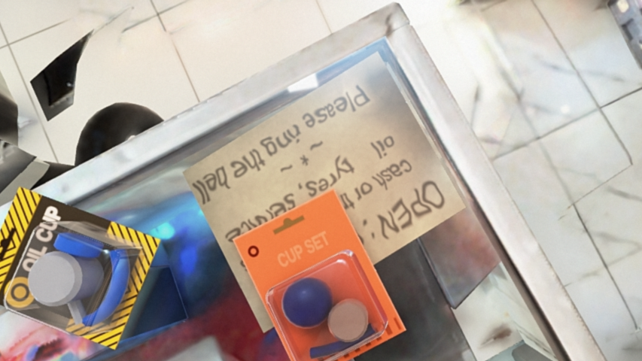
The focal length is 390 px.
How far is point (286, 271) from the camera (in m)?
0.29
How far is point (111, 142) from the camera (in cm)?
93.7
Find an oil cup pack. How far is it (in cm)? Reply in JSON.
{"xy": [93, 288], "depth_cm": 26.4}
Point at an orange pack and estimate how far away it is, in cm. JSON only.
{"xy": [319, 261], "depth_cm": 29.4}
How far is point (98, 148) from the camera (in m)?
0.91
